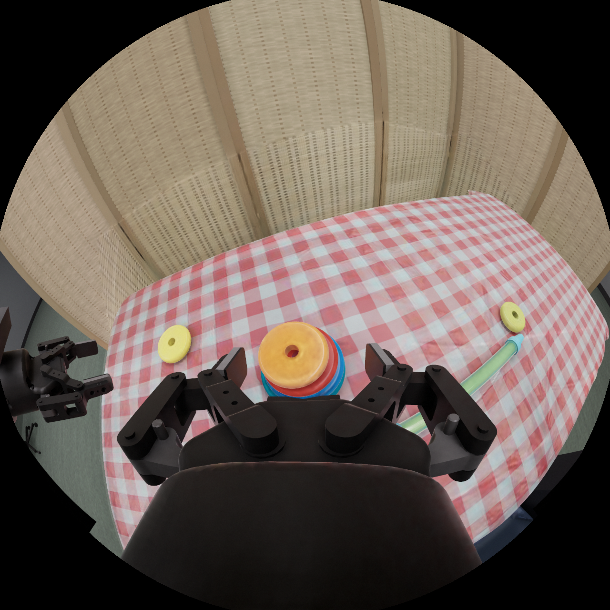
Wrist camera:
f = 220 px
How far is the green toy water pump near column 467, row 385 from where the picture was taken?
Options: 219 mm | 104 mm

219 mm

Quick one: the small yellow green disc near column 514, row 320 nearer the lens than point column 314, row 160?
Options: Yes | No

Yes

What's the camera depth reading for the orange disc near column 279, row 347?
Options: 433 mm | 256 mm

256 mm

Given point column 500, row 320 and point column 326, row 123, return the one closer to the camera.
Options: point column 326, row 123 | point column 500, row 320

point column 500, row 320

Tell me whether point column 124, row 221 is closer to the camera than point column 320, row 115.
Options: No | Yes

No

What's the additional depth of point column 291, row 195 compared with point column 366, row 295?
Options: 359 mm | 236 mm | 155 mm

359 mm

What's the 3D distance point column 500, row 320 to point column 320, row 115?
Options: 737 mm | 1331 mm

737 mm

